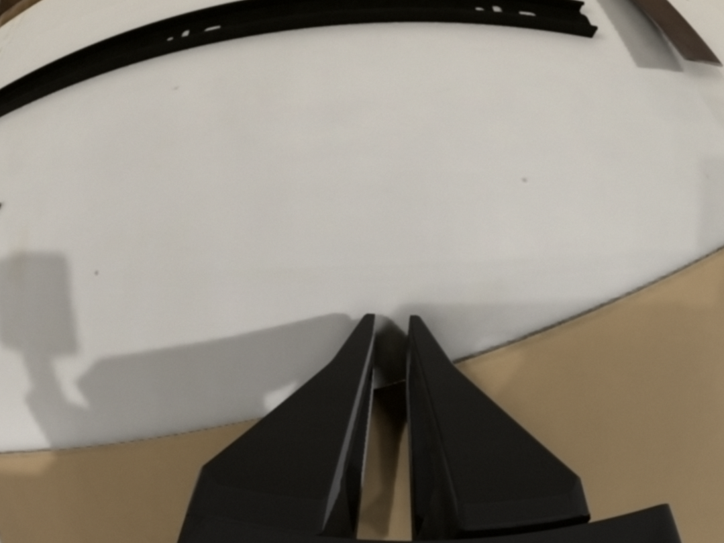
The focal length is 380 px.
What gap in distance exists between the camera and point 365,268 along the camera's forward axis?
4.99 inches

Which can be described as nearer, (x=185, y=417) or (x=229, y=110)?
(x=185, y=417)

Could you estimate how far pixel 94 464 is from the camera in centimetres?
11.4

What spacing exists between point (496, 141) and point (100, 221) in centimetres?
16.7

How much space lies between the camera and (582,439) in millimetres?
106

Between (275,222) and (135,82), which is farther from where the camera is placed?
(135,82)

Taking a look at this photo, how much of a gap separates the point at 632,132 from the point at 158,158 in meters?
0.208

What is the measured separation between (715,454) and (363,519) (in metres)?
0.146

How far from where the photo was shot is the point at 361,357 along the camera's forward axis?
0.084m

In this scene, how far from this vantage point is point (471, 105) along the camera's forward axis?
0.454 feet

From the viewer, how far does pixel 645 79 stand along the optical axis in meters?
0.139

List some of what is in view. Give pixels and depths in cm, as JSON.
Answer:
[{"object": "black drawer slide", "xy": [131, 47], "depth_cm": 15.9}]

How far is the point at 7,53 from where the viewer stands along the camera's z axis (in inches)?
7.30

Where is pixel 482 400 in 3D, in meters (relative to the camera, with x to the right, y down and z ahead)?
(0.022, 0.024, 0.066)

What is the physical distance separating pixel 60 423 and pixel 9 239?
0.102m

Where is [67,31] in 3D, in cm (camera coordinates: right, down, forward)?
(-21.2, -16.7, 17.7)

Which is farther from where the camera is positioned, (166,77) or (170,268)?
(166,77)

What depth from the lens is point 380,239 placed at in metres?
0.129
